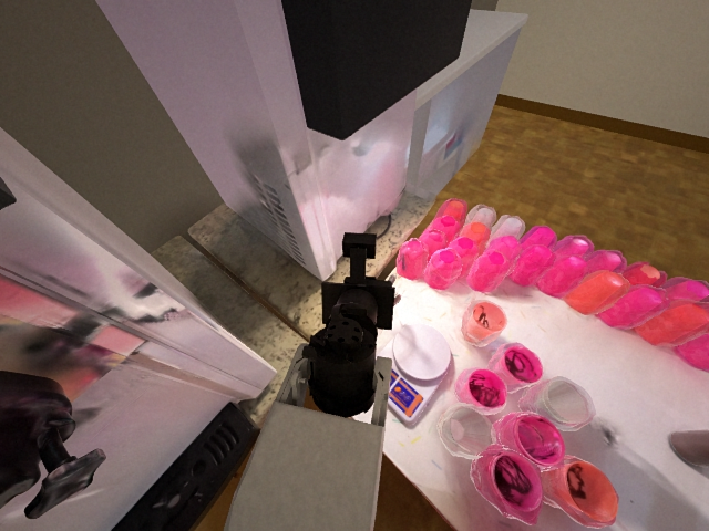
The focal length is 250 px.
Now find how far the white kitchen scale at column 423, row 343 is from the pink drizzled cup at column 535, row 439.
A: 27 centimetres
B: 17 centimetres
A: 27 centimetres
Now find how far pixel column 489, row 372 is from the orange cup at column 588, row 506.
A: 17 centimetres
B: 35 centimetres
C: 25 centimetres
C: 25 centimetres
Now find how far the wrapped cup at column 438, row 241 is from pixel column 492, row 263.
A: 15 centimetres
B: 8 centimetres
A: 15 centimetres
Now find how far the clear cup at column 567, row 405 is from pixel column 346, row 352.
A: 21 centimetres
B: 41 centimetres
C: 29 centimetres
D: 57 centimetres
D: 57 centimetres
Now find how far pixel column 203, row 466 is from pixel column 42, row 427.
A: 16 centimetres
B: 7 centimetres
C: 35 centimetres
C: 35 centimetres
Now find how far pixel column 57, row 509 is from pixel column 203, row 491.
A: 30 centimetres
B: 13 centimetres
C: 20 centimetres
C: 20 centimetres
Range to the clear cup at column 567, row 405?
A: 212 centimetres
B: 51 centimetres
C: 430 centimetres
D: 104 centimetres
B: 51 centimetres
